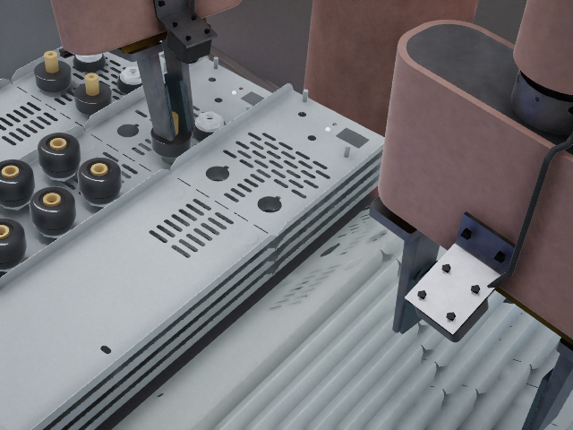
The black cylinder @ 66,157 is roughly 32mm across.
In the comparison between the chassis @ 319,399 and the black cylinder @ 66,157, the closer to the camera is the chassis.
